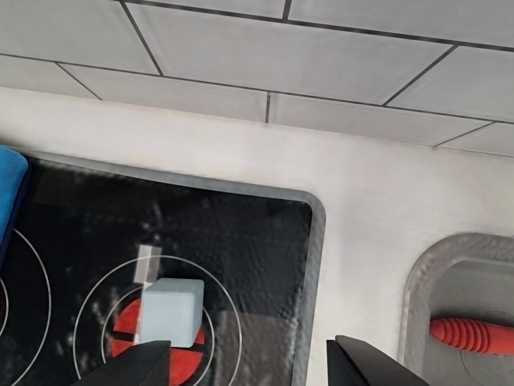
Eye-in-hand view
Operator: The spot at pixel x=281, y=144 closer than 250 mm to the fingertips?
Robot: Yes
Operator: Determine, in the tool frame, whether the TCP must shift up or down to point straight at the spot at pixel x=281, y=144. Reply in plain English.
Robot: For pointing at the spot at pixel x=281, y=144, the required vertical shift in the gripper's own frame is up.
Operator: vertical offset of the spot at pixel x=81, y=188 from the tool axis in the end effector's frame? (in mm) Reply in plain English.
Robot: The up/down move of the end effector in its own frame that lines it up with the spot at pixel x=81, y=188 is 66 mm up.
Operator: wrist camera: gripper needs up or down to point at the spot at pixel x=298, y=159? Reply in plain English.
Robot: To point right at the spot at pixel x=298, y=159, the image-frame shift for the gripper is up.
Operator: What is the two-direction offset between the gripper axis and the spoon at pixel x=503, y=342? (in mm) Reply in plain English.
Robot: Aligning the claw with the spoon at pixel x=503, y=342 in the gripper's frame takes 192 mm to the right and 43 mm down.
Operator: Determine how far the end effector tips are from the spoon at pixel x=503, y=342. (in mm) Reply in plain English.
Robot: The straight-line distance between the gripper tips and the spoon is 222 mm.
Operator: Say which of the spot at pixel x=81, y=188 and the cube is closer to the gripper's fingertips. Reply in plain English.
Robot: Of the spot at pixel x=81, y=188 and the cube, the manipulator's fingertips sit nearer to the cube.
